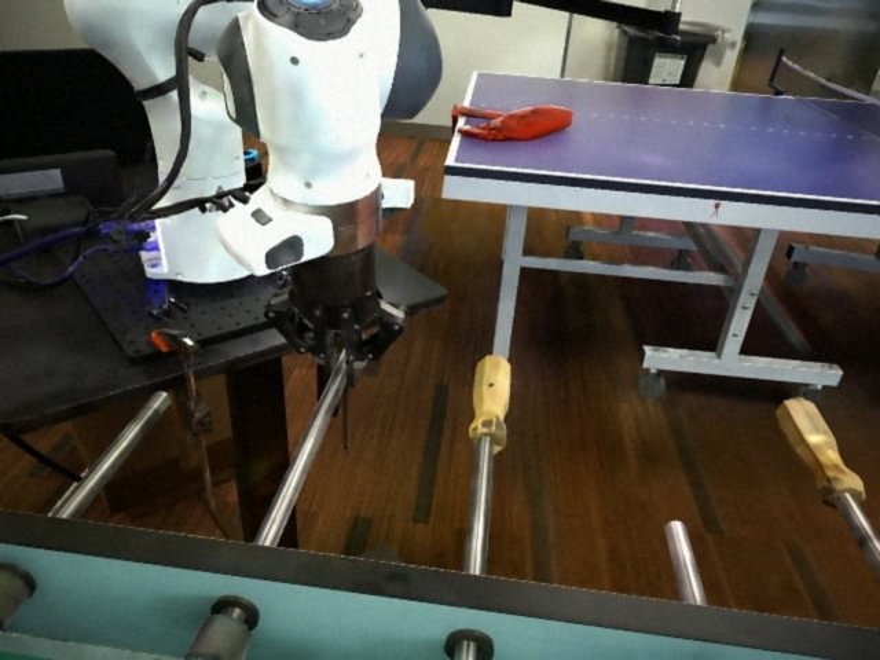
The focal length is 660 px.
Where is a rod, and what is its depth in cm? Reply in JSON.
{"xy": [805, 420], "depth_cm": 61.8}
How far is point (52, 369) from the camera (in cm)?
78.6
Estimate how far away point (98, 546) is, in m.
0.417
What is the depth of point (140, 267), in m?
1.009
